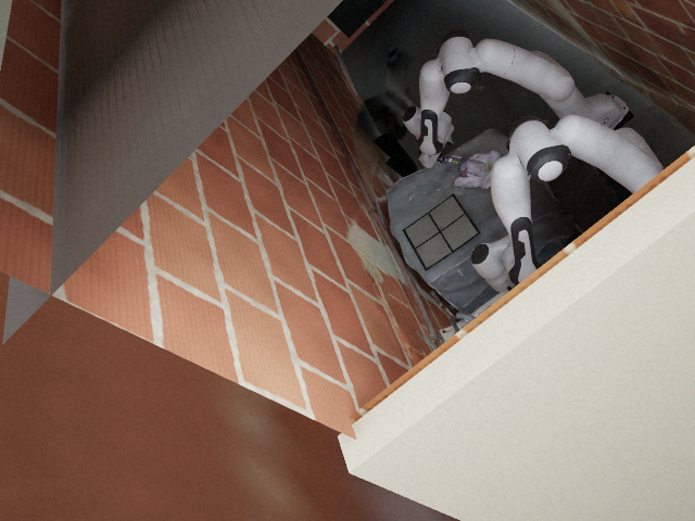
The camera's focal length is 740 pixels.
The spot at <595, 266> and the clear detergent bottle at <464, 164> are 1.56 meters apart.
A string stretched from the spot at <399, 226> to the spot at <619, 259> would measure 1.63 meters.
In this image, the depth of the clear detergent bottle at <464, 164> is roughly 3.04 meters.
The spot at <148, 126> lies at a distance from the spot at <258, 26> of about 0.27 meters.
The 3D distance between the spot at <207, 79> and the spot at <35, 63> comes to 0.77 meters.
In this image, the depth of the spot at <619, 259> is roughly 1.51 meters.
